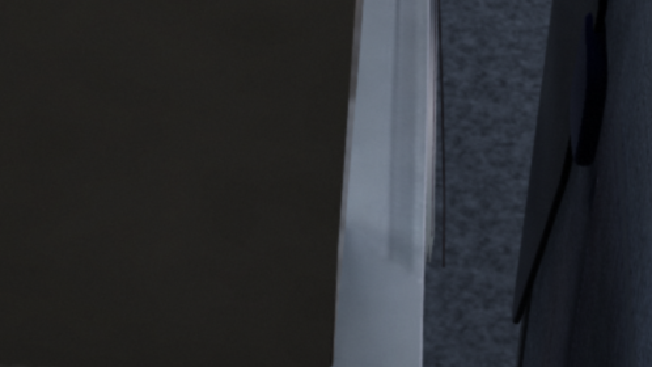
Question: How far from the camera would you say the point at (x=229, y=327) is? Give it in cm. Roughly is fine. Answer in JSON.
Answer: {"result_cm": 106}

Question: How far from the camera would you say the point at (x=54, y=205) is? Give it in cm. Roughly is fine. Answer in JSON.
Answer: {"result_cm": 102}

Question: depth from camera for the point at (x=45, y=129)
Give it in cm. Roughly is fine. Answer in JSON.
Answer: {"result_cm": 100}

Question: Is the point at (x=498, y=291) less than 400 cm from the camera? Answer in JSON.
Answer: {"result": true}

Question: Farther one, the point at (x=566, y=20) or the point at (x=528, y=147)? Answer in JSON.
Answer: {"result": "point at (x=528, y=147)"}

